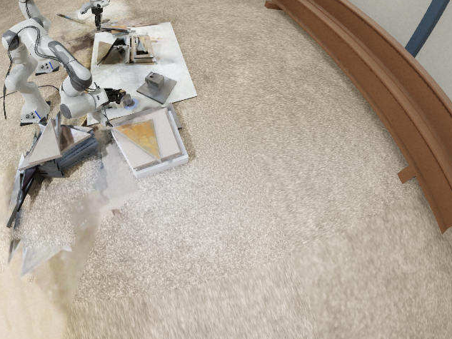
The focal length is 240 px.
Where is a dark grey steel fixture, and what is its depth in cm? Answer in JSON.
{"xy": [160, 88], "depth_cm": 149.4}
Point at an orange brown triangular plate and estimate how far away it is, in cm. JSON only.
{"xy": [146, 128], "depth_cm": 117.7}
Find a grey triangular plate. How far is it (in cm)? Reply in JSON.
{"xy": [49, 142], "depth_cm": 97.5}
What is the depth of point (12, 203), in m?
0.95
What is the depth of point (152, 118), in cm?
122.7
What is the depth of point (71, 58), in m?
0.81
